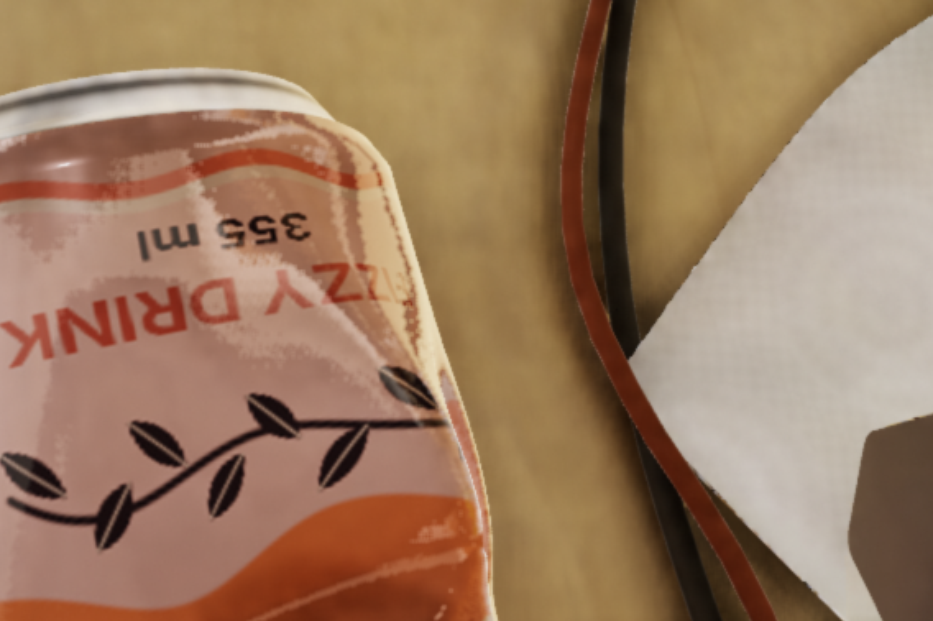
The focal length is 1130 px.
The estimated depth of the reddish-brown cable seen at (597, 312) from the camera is 175mm.
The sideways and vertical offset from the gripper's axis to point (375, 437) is 3mm left and 10mm down.
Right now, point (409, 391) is 24mm from the gripper tips.
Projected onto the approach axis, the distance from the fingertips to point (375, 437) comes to 20mm.
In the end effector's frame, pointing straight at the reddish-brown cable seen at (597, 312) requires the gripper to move down.
